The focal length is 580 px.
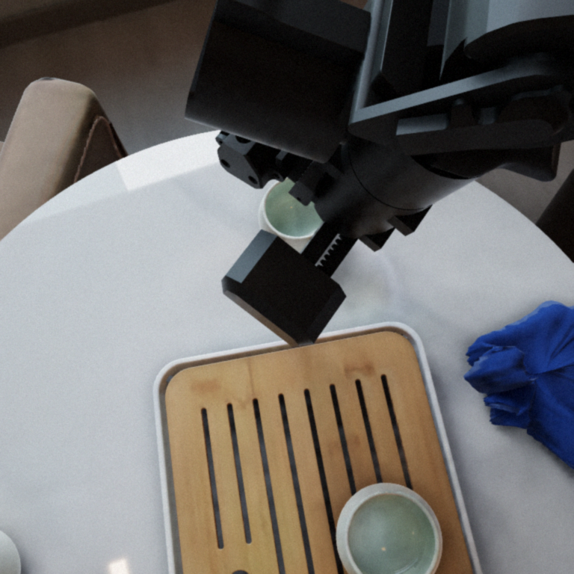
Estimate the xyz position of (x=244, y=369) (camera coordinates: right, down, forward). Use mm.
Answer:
(-32, 62, 430)

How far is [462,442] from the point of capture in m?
0.427

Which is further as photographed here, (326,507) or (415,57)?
(326,507)

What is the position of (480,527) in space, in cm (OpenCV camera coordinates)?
(13.7, 17.0, 40.7)

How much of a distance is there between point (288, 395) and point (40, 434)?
196 millimetres

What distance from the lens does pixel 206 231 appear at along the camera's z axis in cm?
49.7

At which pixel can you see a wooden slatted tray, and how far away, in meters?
(414, 429), 0.409 meters

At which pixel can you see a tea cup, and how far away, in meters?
(409, 541), 0.381 meters

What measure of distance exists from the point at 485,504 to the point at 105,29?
1545 mm

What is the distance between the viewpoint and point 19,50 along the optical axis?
1535mm

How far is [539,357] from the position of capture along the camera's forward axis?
1.411 ft

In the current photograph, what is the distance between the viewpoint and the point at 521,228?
1.582 ft

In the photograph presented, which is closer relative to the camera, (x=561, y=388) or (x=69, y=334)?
(x=561, y=388)

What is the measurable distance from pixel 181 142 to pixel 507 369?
342mm

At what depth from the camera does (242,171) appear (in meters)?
0.301

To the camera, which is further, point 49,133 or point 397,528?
point 49,133

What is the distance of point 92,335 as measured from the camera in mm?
471

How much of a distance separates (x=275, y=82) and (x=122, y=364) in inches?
12.36

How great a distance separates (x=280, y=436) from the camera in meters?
0.412
